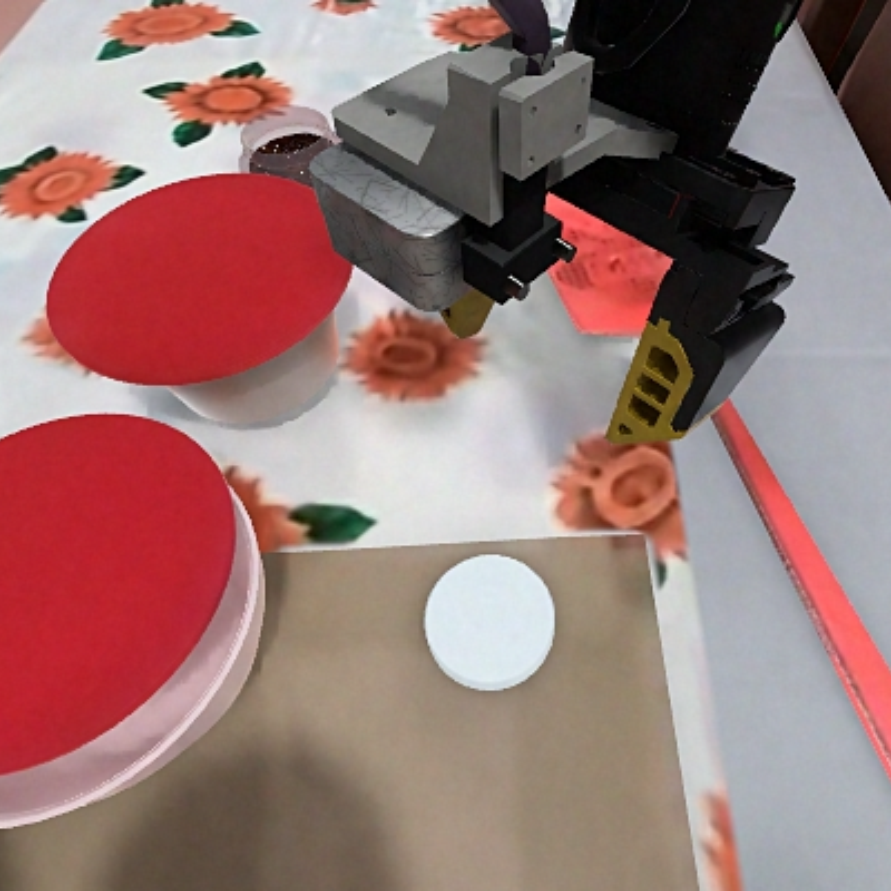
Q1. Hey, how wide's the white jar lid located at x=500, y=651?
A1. approx. 5 cm

